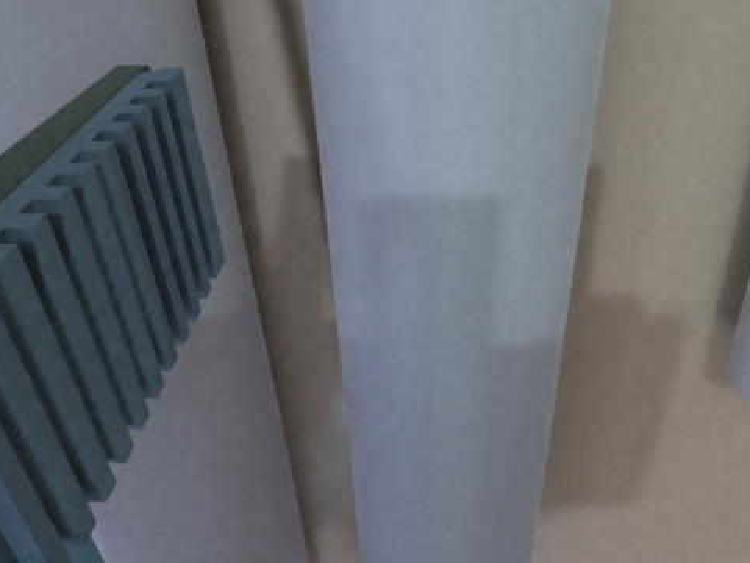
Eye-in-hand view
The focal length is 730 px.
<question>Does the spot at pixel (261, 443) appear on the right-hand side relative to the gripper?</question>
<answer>nope</answer>
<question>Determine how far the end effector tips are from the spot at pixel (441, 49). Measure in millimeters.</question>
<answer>44 millimeters</answer>
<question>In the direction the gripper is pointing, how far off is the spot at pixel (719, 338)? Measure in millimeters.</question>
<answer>111 millimeters</answer>
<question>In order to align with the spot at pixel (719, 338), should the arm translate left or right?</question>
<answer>right</answer>
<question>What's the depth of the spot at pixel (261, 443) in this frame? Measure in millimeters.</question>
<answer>189 millimeters</answer>
